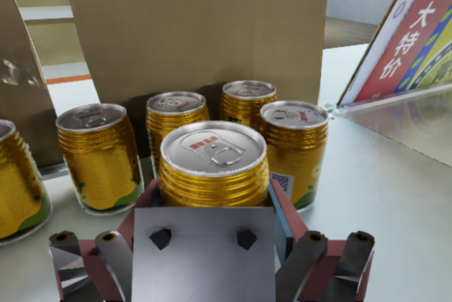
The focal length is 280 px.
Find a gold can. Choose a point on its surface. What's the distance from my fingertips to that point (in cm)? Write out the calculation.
Where the fingertips would meet: at (214, 189), depth ≈ 18.5 cm
Gold can: at (16, 208), depth ≈ 22.7 cm
Ahead = object depth − fingertip depth = 22.7 − 18.5 = 4.2 cm
Right of the fingertips ≈ -16.3 cm
Down from the fingertips ≈ 2.2 cm
Total distance = √(ahead² + right² + down²) = √(4.2² + (-16.3)² + 2.2²) = 17.0 cm
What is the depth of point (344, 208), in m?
0.267
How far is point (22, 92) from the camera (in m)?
0.274
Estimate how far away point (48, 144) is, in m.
0.315
